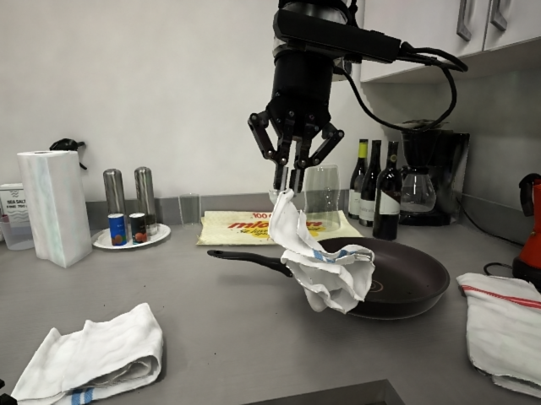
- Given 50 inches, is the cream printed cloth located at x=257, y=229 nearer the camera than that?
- Yes
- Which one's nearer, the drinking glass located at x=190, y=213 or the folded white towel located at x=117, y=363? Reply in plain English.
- The drinking glass located at x=190, y=213 and the folded white towel located at x=117, y=363 differ in depth, and the closer of them is the folded white towel.
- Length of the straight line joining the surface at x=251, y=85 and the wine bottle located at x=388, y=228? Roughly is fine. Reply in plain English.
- The straight-line distance between the surface at x=251, y=85 and the wine bottle located at x=388, y=228 is 26 inches.
